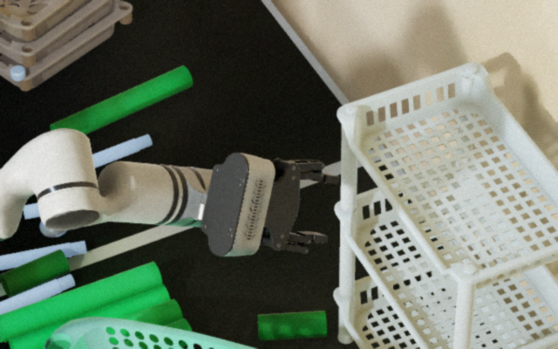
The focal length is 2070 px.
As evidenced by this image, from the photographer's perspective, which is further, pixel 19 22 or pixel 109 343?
pixel 19 22

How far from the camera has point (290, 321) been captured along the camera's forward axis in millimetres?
2398

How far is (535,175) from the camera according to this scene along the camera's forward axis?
2147 mm

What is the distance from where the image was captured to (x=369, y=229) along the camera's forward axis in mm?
2289

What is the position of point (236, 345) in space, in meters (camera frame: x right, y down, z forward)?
(-0.045, 0.181, 2.201)

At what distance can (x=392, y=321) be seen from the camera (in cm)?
238.0

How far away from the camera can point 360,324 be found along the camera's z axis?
237.8 centimetres

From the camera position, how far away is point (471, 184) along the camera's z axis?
7.017ft

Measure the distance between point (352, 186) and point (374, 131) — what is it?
0.071 m

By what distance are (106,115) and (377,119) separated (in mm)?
569

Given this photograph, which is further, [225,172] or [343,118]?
[343,118]

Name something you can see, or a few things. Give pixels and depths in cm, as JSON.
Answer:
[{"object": "short green rod", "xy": [287, 325], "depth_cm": 239.7}, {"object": "long green rod", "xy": [137, 283], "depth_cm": 241.8}, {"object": "white basket", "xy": [545, 171], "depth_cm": 213.4}]

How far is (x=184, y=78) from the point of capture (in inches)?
106.45

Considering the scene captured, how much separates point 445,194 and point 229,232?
30.6 cm

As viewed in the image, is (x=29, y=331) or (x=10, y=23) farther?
(x=10, y=23)

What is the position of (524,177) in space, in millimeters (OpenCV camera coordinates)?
(254, 3, 2145)

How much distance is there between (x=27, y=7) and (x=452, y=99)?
0.740 meters

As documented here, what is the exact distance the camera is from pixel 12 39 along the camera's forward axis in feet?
8.993
